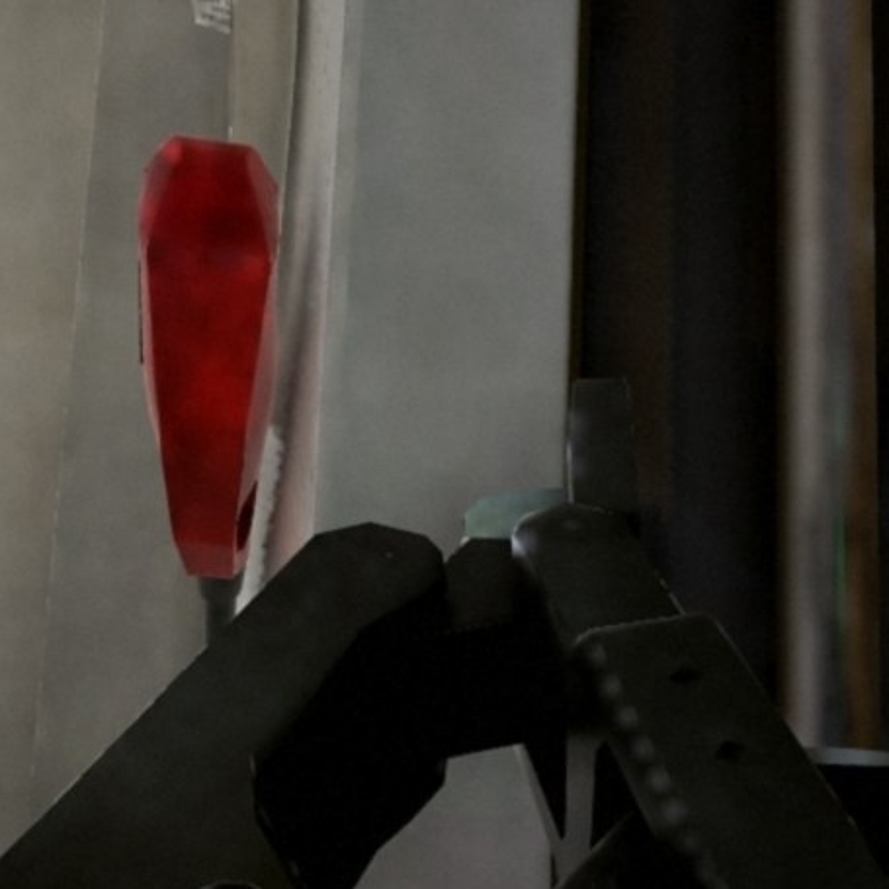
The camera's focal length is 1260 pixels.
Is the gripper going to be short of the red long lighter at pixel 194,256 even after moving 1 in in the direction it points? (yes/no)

Yes.

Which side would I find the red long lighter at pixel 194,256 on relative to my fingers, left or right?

Left.

